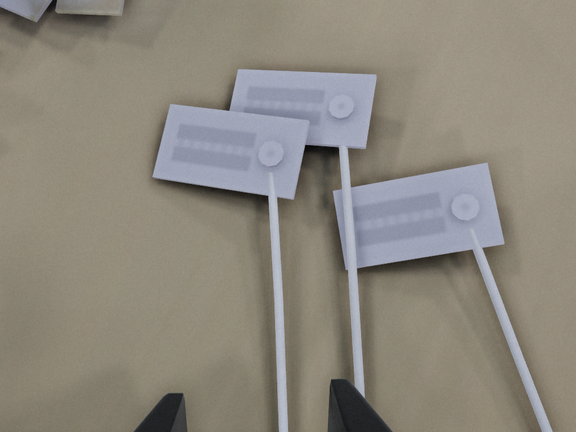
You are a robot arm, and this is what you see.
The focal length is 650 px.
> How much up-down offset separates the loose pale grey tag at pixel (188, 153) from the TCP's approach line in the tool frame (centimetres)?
up: 2.0
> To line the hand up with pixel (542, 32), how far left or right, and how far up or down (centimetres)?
right: 8.5; up: 4.2
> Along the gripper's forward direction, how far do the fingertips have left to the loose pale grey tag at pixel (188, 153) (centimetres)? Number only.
7.3
